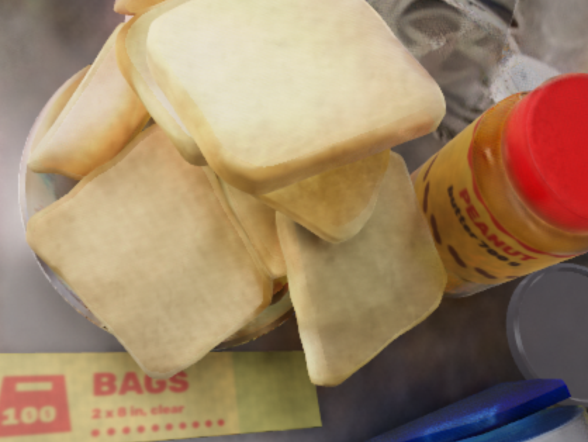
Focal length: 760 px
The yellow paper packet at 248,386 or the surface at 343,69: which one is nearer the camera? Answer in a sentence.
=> Depth-wise, of the yellow paper packet at 248,386 and the surface at 343,69, the nearer is the surface at 343,69.
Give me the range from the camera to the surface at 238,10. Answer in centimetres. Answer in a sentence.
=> The camera sees the surface at 238,10 at a depth of 29.2 centimetres.
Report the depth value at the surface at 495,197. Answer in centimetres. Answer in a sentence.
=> From the lens, the surface at 495,197 is about 38.4 centimetres away.
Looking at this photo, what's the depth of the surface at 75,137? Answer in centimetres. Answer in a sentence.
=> As far as I can tell, the surface at 75,137 is 36.2 centimetres from the camera.
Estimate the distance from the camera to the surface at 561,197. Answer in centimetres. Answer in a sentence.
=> The camera is separated from the surface at 561,197 by 35.9 centimetres.
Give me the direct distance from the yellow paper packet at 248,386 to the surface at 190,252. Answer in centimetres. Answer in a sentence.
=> distance from the yellow paper packet at 248,386 to the surface at 190,252 is roughly 11.5 centimetres
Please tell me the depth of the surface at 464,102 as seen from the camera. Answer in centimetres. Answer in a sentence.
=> The surface at 464,102 has a depth from the camera of 55.7 centimetres.
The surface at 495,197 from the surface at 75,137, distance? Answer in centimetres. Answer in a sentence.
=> The 3D distance between the surface at 495,197 and the surface at 75,137 comes to 20.9 centimetres.
